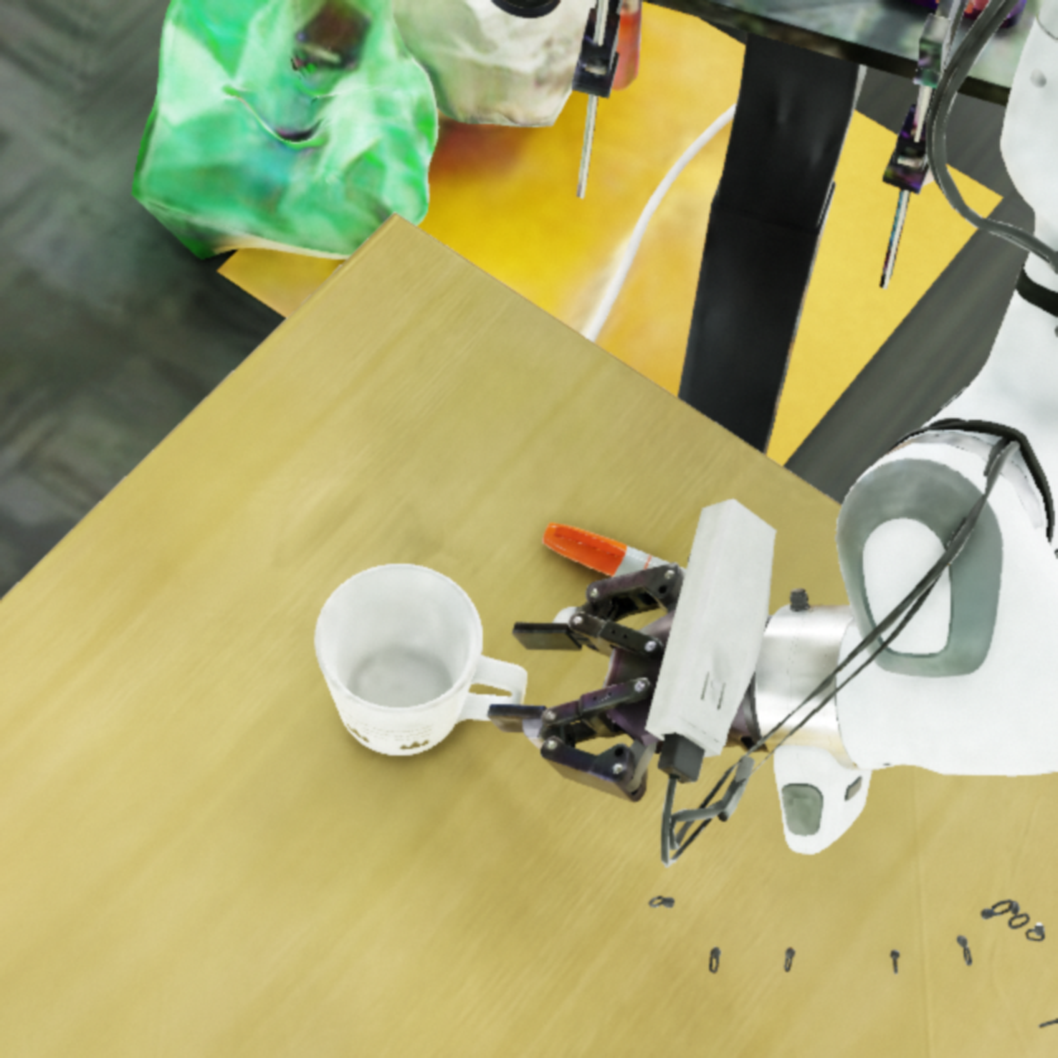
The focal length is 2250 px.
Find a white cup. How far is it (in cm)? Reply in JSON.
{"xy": [390, 670], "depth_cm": 136.0}
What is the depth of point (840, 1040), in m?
1.271
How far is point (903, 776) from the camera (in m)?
1.351
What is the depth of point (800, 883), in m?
1.315
